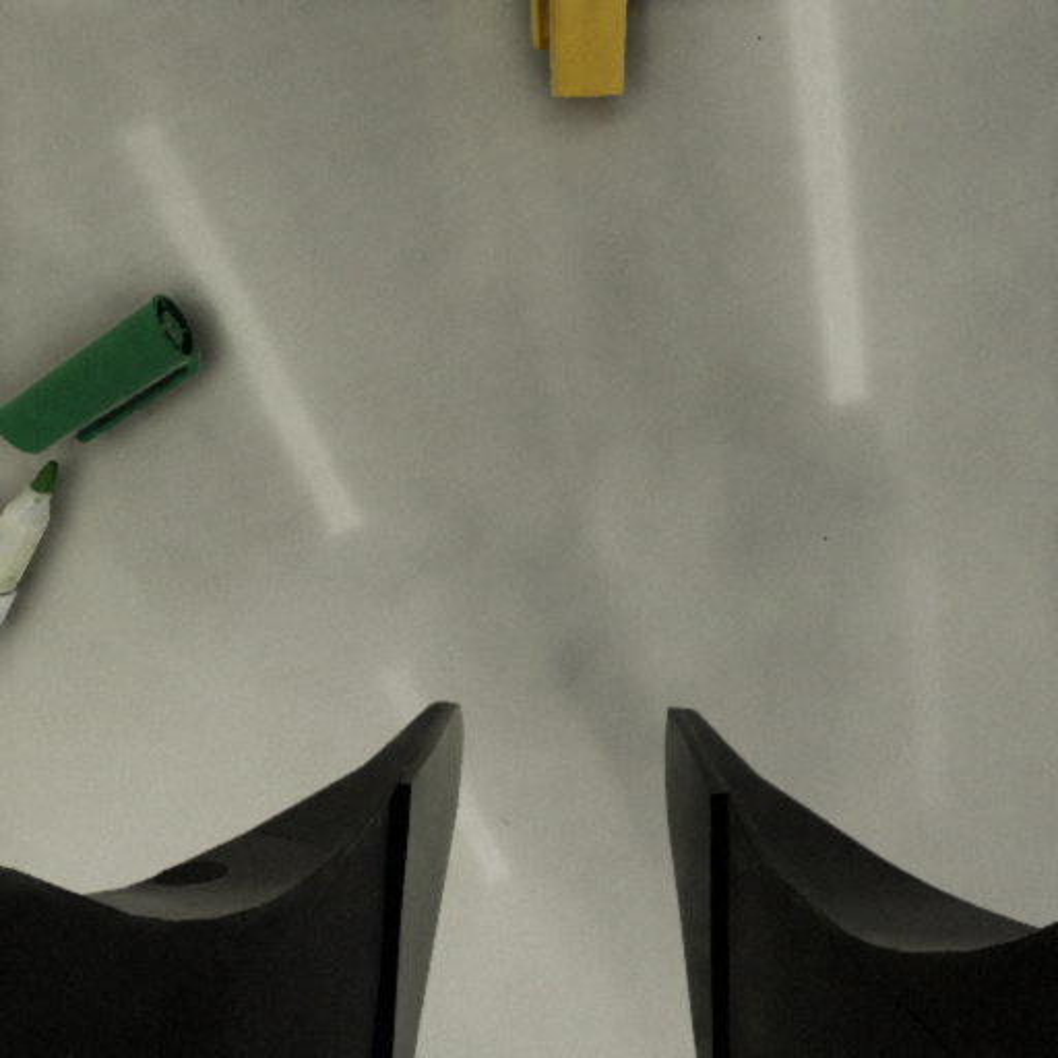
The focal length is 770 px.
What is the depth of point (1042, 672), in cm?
18.4
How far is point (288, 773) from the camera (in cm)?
20.6
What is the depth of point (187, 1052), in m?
0.05
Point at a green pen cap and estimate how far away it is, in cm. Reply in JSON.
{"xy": [133, 354], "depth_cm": 13.4}
